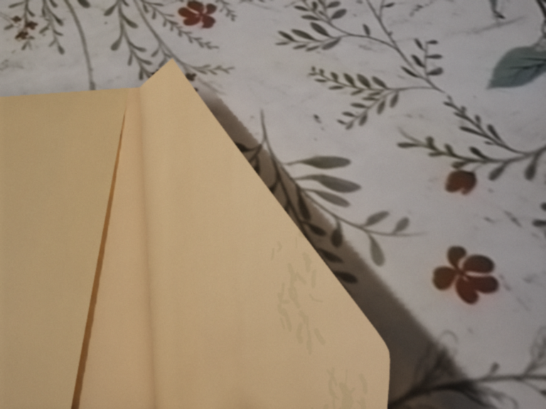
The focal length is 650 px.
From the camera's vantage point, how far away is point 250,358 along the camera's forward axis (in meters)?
0.130

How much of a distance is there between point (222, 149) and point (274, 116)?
46 mm

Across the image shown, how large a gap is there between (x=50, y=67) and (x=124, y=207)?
0.213 ft

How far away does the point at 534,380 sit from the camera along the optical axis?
0.155m

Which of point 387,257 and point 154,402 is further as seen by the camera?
point 387,257

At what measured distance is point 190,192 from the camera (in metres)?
0.162

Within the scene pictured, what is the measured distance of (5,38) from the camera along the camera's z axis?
8.54 inches

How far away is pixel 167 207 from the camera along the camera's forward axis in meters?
0.167

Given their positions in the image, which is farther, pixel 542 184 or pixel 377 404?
pixel 542 184

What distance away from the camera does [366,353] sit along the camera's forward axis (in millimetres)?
115

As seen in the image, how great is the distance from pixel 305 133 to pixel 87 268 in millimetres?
76

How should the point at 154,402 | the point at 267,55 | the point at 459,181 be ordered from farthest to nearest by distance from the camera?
the point at 267,55 > the point at 459,181 > the point at 154,402

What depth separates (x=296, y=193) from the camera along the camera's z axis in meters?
0.184

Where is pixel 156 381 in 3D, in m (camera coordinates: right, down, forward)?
(-0.026, 0.040, 0.146)

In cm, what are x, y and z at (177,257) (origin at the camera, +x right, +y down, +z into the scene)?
(-2.3, 1.3, 15.7)

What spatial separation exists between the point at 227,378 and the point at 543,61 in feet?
0.525

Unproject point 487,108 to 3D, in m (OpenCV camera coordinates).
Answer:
(0.068, -0.031, 0.208)

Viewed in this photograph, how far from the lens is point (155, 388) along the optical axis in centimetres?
14.6

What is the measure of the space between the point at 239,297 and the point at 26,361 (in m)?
0.051

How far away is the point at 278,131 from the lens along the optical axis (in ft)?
0.650

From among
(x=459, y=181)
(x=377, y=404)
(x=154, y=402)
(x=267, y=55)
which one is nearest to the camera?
(x=377, y=404)

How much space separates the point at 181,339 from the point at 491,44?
0.152m

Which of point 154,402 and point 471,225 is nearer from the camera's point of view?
point 154,402
